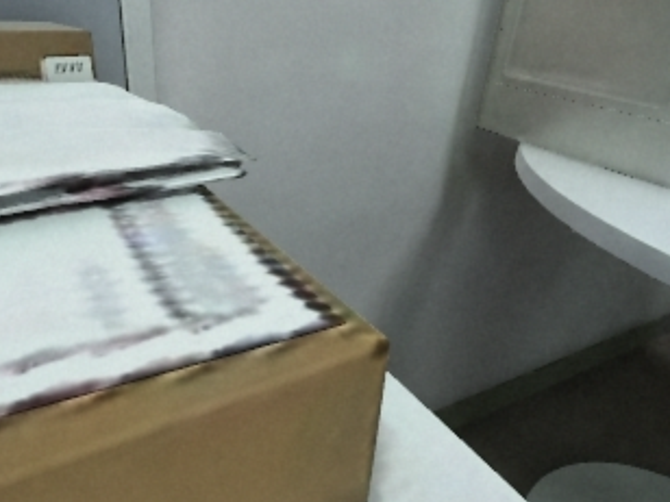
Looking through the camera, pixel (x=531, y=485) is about 114 centimetres away.
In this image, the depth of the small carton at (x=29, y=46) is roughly 36 centimetres.
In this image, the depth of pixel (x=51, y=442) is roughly 11 centimetres.
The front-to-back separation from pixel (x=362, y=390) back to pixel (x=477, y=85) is 66 centimetres.
